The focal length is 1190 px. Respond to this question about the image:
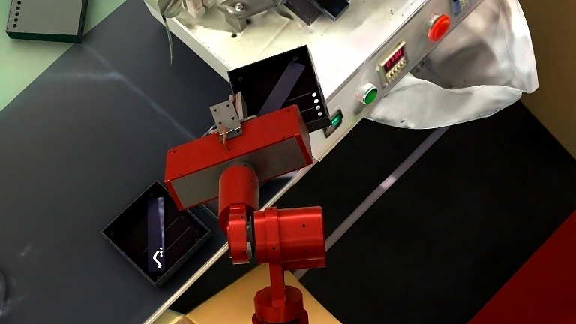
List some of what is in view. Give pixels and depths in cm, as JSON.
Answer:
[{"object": "black housing", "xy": [246, 77], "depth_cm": 150.7}, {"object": "strip", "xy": [289, 85], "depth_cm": 148.1}, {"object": "red stop button", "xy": [439, 28], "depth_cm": 164.2}]

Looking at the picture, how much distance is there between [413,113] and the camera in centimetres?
177.4

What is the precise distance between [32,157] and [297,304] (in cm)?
61.3

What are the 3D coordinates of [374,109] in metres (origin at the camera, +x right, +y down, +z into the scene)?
(0.129, -0.077, 1.761)

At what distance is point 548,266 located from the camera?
2.093 m

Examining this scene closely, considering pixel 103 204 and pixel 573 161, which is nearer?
pixel 103 204

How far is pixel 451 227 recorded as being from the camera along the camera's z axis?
94.85 inches

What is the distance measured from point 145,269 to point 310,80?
36.4 cm

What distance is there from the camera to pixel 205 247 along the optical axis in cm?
163.3

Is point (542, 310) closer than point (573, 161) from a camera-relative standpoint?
Yes

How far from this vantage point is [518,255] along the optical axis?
7.823ft

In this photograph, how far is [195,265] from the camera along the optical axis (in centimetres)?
162.5

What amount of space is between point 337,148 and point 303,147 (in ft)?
3.820

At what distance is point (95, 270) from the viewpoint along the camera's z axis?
5.338 ft

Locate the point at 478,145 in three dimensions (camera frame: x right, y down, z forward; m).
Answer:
(0.396, -0.034, 2.467)

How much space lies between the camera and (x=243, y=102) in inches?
57.75

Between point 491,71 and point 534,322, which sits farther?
point 534,322
